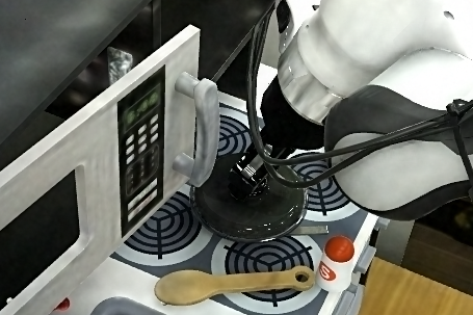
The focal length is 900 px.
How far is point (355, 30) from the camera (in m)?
0.673
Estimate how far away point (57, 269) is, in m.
0.595
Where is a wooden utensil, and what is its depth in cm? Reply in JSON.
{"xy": [181, 286], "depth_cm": 88.1}
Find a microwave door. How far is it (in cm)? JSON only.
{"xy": [10, 271], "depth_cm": 55.8}
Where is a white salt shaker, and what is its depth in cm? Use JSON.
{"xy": [343, 248], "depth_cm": 87.5}
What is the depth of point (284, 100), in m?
0.771
